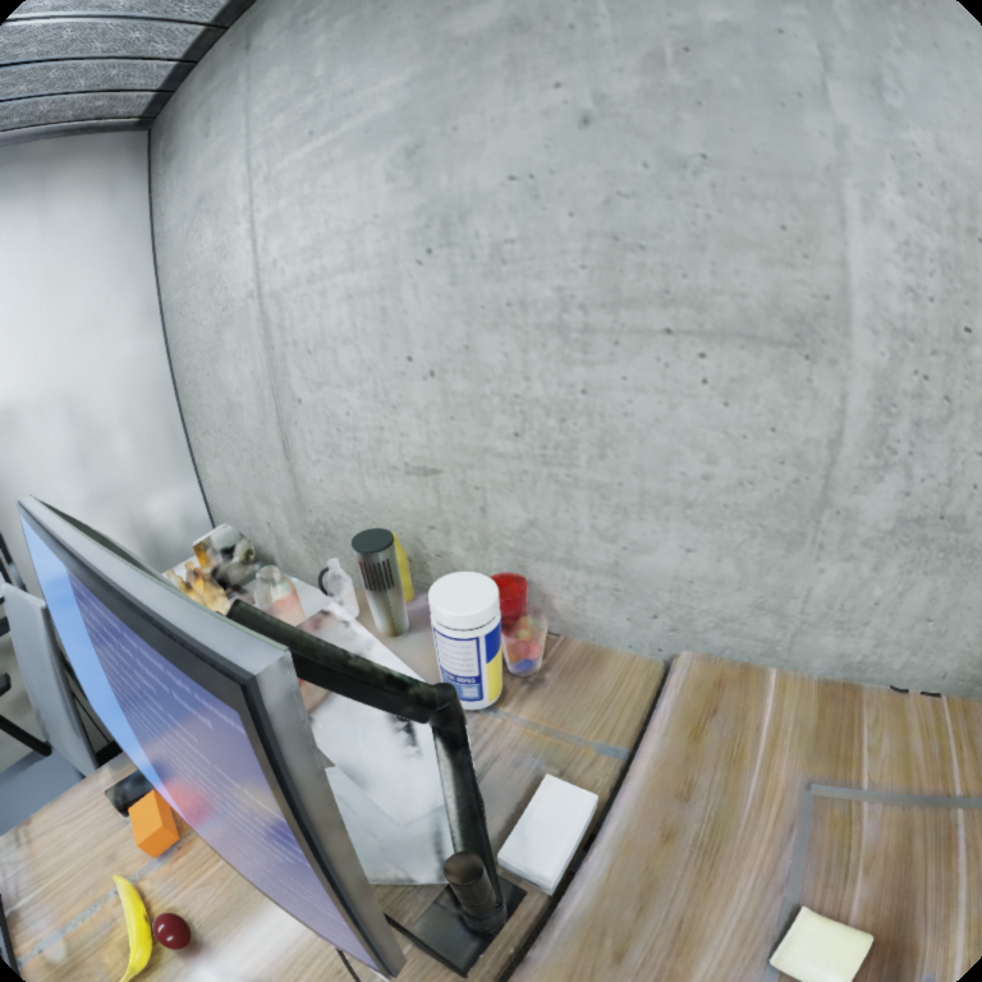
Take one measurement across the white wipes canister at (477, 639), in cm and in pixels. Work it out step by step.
True size ≈ 9.9 cm
Edges: (434, 644), (501, 637)
Size in pixels = √((501 − 434)² + (644 − 637)²) = 67 px
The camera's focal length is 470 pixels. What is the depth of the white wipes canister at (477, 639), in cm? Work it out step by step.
Depth = focal length × true size ÷ size in pixels = 470 × 9.9 ÷ 67 = 69.4 cm
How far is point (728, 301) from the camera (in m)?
0.51
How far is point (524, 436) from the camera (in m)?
0.75
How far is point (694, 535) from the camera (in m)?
0.66
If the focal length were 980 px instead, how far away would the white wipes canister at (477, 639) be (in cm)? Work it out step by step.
Depth = focal length × true size ÷ size in pixels = 980 × 9.9 ÷ 67 = 144.8 cm
